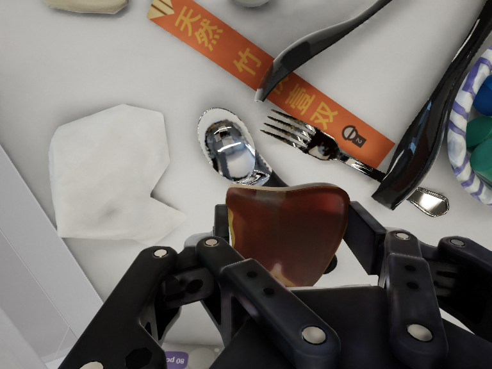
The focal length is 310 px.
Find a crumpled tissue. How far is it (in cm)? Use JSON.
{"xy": [83, 177], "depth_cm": 21.7}
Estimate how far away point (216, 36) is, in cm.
23.7
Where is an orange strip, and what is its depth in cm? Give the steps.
Location: (186, 26)
Opposite edges: (200, 53), (221, 21)
Apparent size = √((221 - 200)² + (53 - 21)²) = 38 px
Actual size ≈ 2.8 cm
Depth = focal length · actual size / apparent size = 310 · 2.8 / 38 = 22.8 cm
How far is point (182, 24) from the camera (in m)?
0.23
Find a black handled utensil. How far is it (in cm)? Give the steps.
Location: (245, 166)
Opposite edges: (216, 171), (253, 144)
Apparent size = √((253 - 216)² + (171 - 144)²) = 46 px
Actual size ≈ 3.7 cm
Depth = focal length · actual size / apparent size = 310 · 3.7 / 46 = 24.9 cm
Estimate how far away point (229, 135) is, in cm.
25.9
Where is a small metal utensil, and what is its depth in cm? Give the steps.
Location: (319, 150)
Opposite edges: (319, 159), (330, 136)
Apparent size = √((330 - 319)² + (159 - 136)²) = 25 px
Actual size ≈ 2.1 cm
Depth = focal length · actual size / apparent size = 310 · 2.1 / 25 = 26.0 cm
